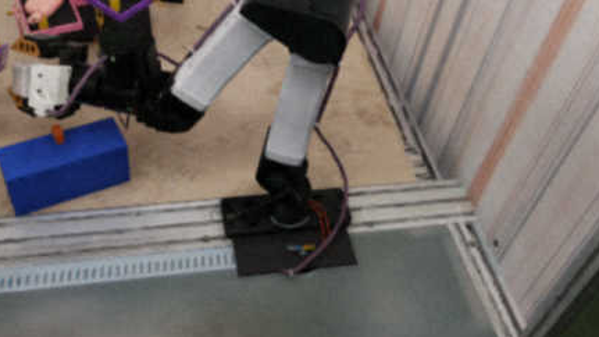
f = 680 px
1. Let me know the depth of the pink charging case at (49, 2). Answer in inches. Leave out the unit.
42.2
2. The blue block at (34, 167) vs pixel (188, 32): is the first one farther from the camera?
nope
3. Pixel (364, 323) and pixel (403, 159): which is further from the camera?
pixel (403, 159)
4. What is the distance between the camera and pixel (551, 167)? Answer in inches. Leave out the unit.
36.1
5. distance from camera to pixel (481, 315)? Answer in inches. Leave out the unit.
39.3
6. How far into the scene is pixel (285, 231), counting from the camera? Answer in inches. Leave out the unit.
41.0
